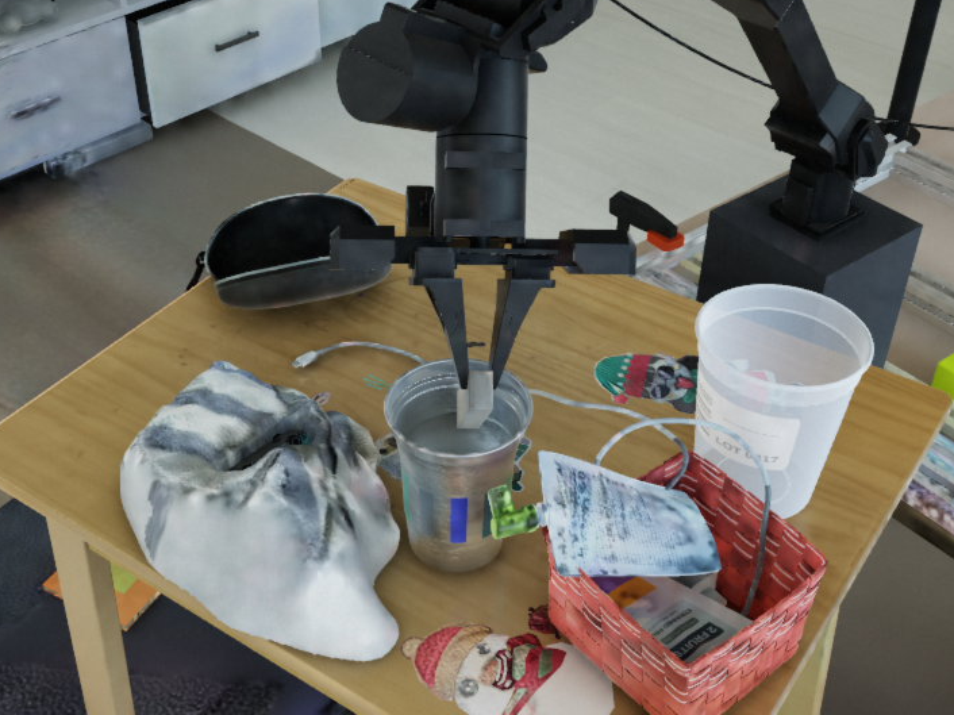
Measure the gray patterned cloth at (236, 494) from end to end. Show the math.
Actual size ~ 19.8 cm
Opposite edges: (133, 441), (381, 569)
Size in the image = sqrt((381 - 133)**2 + (569 - 441)**2) = 279 px
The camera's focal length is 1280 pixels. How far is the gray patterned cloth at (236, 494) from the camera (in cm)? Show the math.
Depth = focal length * actual size / size in the image = 1280 * 19.8 / 279 = 90.8 cm
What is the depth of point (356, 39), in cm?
73.2
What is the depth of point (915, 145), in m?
1.773
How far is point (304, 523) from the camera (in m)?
0.831
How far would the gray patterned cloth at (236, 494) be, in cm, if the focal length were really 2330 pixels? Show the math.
Depth = focal length * actual size / size in the image = 2330 * 19.8 / 279 = 165.4 cm
